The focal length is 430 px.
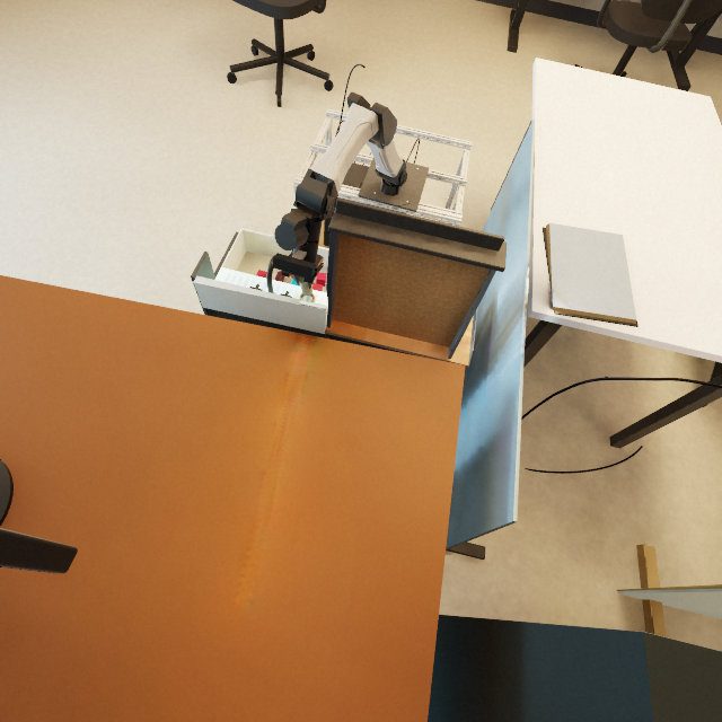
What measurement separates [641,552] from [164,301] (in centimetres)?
201.6

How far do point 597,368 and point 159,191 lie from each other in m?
2.204

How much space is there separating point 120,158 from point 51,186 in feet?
1.155

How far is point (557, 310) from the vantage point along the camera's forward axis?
3.400 ft

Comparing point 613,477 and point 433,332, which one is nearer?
point 433,332

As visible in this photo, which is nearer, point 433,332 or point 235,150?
point 433,332

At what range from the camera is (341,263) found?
0.968 m

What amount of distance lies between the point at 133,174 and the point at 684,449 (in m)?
2.776

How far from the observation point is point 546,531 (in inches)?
57.85

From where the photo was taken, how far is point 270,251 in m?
1.349

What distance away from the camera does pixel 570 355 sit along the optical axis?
1.850 meters

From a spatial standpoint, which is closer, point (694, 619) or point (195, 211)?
point (694, 619)

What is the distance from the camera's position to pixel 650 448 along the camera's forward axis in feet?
5.473

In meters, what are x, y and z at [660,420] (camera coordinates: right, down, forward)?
(0.999, 0.198, 1.418)

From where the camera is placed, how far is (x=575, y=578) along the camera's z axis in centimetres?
140.5

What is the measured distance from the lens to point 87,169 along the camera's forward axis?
83.33 inches

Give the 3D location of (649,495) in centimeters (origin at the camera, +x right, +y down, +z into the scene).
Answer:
(106.5, 49.8, 157.1)
